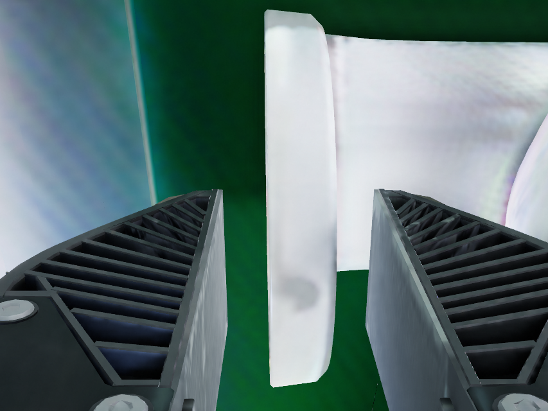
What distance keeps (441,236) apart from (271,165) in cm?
3.0

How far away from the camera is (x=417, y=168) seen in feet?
0.481

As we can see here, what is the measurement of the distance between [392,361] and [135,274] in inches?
1.52

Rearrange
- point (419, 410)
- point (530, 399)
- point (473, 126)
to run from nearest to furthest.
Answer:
1. point (530, 399)
2. point (419, 410)
3. point (473, 126)

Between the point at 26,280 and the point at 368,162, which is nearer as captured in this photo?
the point at 26,280

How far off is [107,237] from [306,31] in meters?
0.055

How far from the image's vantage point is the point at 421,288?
8.4 centimetres

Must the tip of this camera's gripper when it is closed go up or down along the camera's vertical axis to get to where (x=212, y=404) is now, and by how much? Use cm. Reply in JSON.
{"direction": "down", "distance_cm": 1.8}

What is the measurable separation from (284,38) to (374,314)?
0.166 feet

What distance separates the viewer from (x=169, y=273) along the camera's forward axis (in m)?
0.088

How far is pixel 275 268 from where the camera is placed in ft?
0.381

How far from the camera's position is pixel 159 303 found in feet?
0.267

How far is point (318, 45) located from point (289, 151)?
0.024m

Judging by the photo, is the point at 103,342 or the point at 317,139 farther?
the point at 317,139

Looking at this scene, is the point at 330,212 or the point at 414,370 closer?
the point at 414,370

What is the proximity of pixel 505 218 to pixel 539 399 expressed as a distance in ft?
0.310

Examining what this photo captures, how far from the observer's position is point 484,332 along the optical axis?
0.250 feet

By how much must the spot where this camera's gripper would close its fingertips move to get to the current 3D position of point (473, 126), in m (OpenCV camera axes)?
(0.036, -0.026, 0.018)

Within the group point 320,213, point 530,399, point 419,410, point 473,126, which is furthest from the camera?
point 473,126

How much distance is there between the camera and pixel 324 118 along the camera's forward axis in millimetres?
118

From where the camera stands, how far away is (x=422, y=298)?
82 millimetres

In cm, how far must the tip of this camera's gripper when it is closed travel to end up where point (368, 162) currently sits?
3.2

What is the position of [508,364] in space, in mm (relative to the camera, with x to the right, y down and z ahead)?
(23, 16, 71)

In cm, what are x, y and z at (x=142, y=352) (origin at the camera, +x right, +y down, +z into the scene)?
(-1.3, 1.4, 7.0)

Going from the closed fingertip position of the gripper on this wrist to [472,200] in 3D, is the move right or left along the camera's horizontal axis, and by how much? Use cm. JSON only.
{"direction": "right", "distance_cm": 3.8}

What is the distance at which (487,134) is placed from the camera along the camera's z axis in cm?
14.4

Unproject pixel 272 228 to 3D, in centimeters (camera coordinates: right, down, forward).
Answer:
(0.0, 0.4, 11.5)
